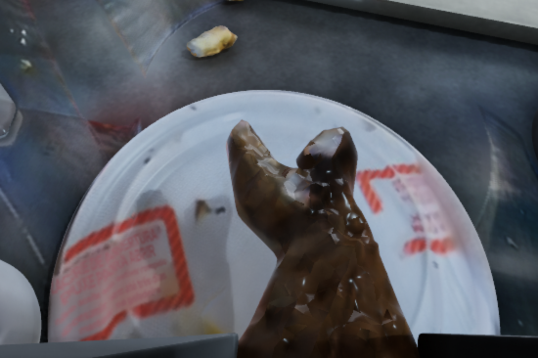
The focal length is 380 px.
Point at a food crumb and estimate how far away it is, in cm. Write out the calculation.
Position in the image: (207, 43)
Opposite edges: (190, 52), (231, 32)
Span in the image = √((231 - 190)² + (52 - 32)²) = 46 px
Physical span ≈ 2.6 cm
Depth = focal length × physical span / span in the image = 380 × 2.6 / 46 = 21.5 cm
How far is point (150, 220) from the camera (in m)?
0.162
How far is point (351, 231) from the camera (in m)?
0.092
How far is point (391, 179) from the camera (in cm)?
17.0
